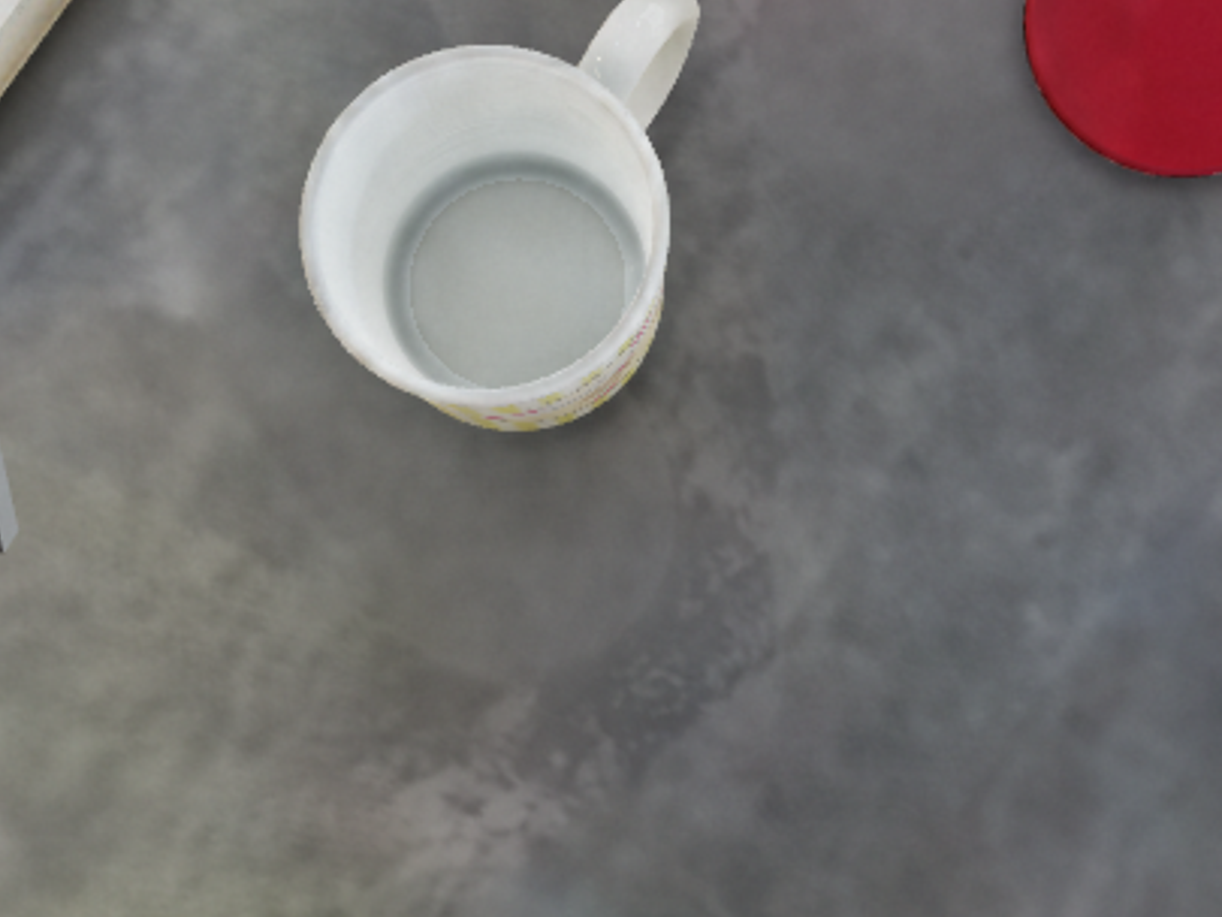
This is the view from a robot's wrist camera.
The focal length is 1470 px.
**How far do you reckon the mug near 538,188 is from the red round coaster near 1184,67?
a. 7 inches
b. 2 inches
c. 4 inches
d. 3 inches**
a.

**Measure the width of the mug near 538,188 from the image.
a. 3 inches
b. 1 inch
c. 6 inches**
a.

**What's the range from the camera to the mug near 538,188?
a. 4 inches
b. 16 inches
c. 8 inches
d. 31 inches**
b.

